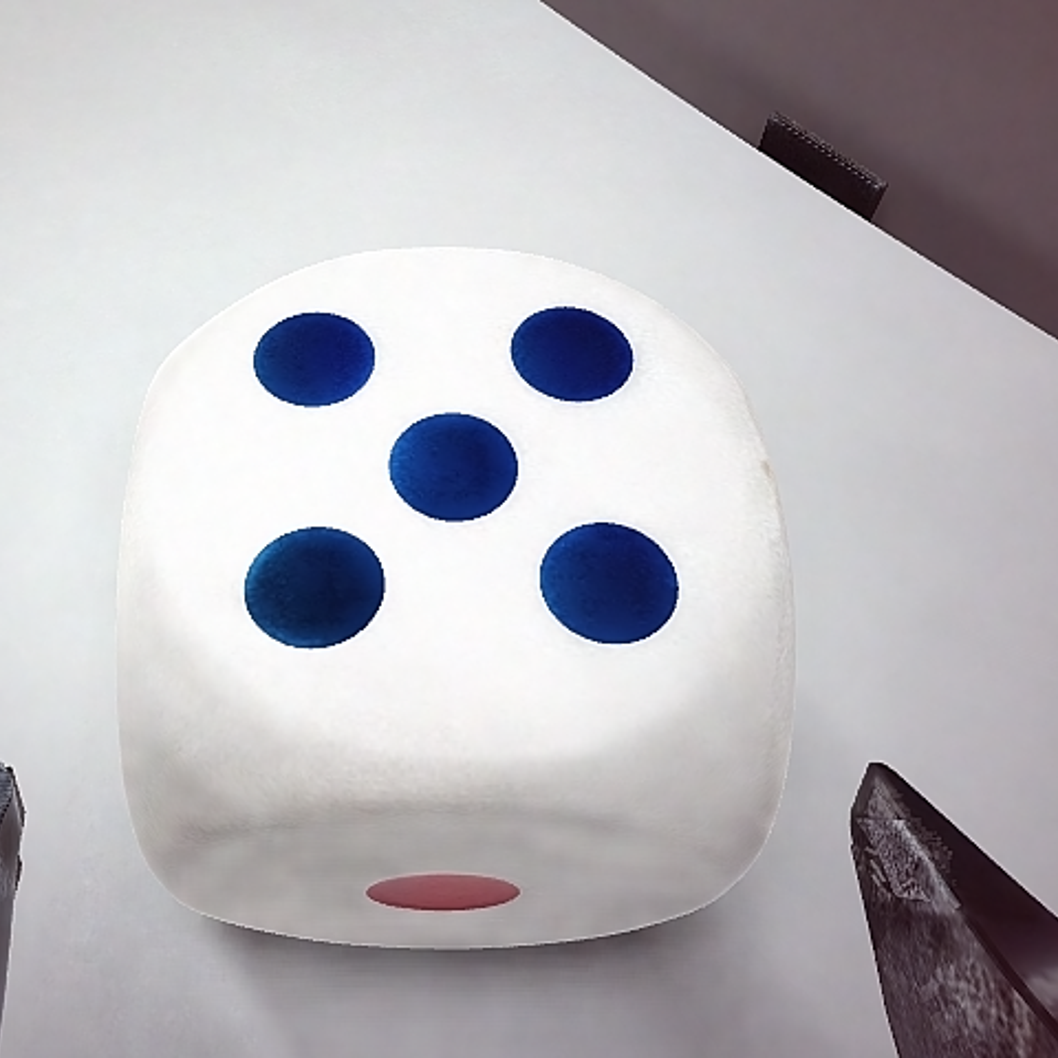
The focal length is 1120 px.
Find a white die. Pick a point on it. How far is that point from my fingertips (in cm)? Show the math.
Where the fingertips would meet: pixel (435, 805), depth: about 12.0 cm
White die: pixel (393, 666), depth: about 12.2 cm
Ahead = object depth - fingertip depth = 12.2 - 12.0 = 0.2 cm
Right of the fingertips: about -0.4 cm
Down from the fingertips: about -1.4 cm
Distance = sqrt(ahead^2 + right^2 + down^2) = sqrt(0.2^2 + (-0.4)^2 + (-1.4)^2) = 1.5 cm
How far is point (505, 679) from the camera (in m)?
0.121
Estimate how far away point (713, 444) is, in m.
0.137
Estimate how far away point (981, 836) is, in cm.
19.4
